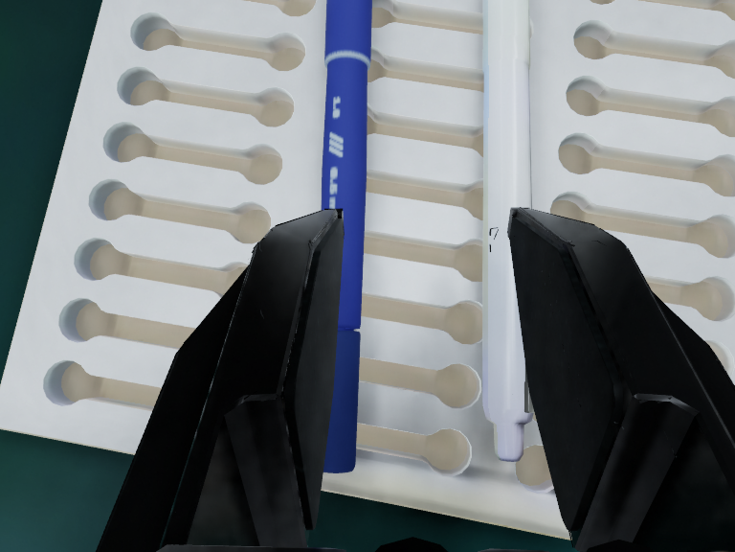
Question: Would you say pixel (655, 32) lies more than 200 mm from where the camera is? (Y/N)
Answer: N

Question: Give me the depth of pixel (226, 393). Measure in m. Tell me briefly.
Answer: The estimated depth of pixel (226, 393) from the camera is 0.056 m.

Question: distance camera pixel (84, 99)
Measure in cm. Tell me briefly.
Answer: In camera coordinates, pixel (84, 99) has a depth of 15.6 cm.

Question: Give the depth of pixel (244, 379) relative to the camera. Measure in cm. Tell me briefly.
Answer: Looking through the camera, pixel (244, 379) is about 5.7 cm away.

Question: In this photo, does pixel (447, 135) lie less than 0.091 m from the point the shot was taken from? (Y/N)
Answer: N

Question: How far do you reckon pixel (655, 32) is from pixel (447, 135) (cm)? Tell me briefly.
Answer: Pixel (655, 32) and pixel (447, 135) sit about 5.9 cm from each other.

